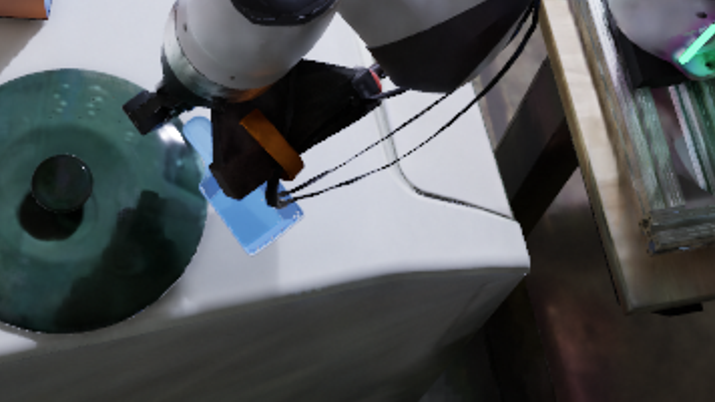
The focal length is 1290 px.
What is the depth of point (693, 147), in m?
1.33
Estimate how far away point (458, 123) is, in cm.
125.9
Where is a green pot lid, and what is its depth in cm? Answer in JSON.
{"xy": [105, 242], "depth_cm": 110.7}
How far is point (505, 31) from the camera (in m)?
0.80
